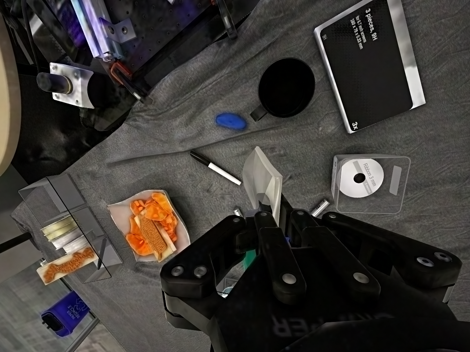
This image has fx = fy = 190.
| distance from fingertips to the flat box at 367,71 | 0.322 m |
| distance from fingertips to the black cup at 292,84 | 0.267 m |
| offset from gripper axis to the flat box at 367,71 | 0.202 m to the right and 0.149 m up |
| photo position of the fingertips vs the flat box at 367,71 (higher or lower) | lower |
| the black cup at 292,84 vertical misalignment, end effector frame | 0.131 m up |
